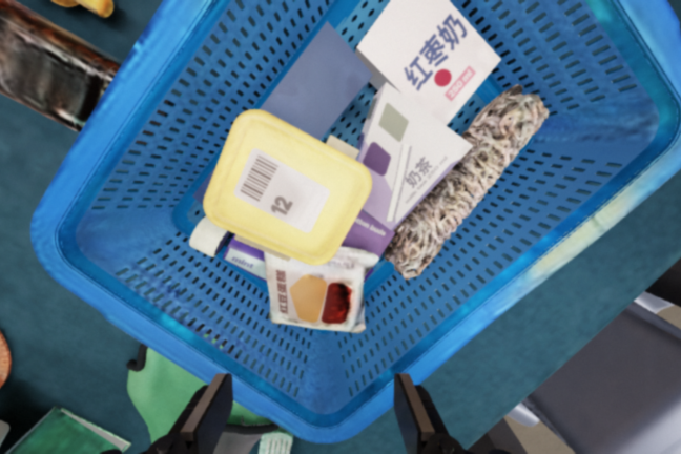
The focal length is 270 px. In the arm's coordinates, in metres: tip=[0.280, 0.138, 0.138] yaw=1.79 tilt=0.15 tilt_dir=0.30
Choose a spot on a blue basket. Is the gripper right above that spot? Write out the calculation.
Blue basket: at (77, 235)
Going straight down, the gripper lands at: (318, 300)
Gap right in the image: about -0.156 m
Gap up in the image: about 0.068 m
Image right, in the arm's axes = (cos(yaw), sin(yaw)) = (cos(1.79), sin(1.79)) = (-0.217, 0.976)
Image up, in the arm's axes = (-sin(yaw), cos(yaw)) = (-0.976, -0.217)
Move = gap right * image right + gap up * image up = -0.156 * (-0.217, 0.976) + 0.068 * (-0.976, -0.217) = (-0.033, -0.167) m
Goal = tip + move = (0.280, 0.138) + (-0.033, -0.167) = (0.247, -0.029) m
Length of the move = sqrt((-0.033)^2 + (-0.167)^2) = 0.170 m
Lined up (within 0.02 m)? 0.170 >= 0.02, so no
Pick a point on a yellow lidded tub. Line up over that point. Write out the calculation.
Yellow lidded tub: at (265, 178)
Going straight down, the gripper lands at: (318, 300)
Gap right in the image: about -0.027 m
Gap up in the image: about 0.107 m
Image right, in the arm's axes = (cos(yaw), sin(yaw)) = (cos(1.79), sin(1.79)) = (-0.217, 0.976)
Image up, in the arm's axes = (-sin(yaw), cos(yaw)) = (-0.976, -0.217)
Move = gap right * image right + gap up * image up = -0.027 * (-0.217, 0.976) + 0.107 * (-0.976, -0.217) = (-0.099, -0.050) m
Goal = tip + move = (0.280, 0.138) + (-0.099, -0.050) = (0.181, 0.088) m
Length of the move = sqrt((-0.099)^2 + (-0.050)^2) = 0.111 m
Already lined up (within 0.02 m)? 0.111 >= 0.02, so no
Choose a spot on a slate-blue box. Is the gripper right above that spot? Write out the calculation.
Slate-blue box: at (330, 91)
Going straight down, the gripper lands at: (318, 300)
Gap right in the image: about 0.010 m
Gap up in the image: about 0.163 m
Image right, in the arm's axes = (cos(yaw), sin(yaw)) = (cos(1.79), sin(1.79)) = (-0.217, 0.976)
Image up, in the arm's axes = (-sin(yaw), cos(yaw)) = (-0.976, -0.217)
Move = gap right * image right + gap up * image up = 0.010 * (-0.217, 0.976) + 0.163 * (-0.976, -0.217) = (-0.161, -0.026) m
Goal = tip + move = (0.280, 0.138) + (-0.161, -0.026) = (0.119, 0.112) m
Length of the move = sqrt((-0.161)^2 + (-0.026)^2) = 0.163 m
Lined up (within 0.02 m)? 0.163 >= 0.02, so no
